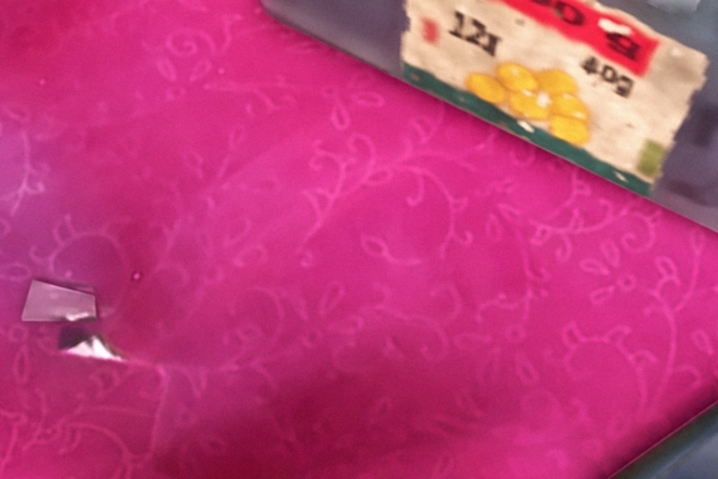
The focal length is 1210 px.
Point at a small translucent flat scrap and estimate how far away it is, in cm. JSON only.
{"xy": [38, 302], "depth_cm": 24.2}
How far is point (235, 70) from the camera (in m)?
0.27
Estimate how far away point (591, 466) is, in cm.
24.1
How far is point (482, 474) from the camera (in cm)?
23.8
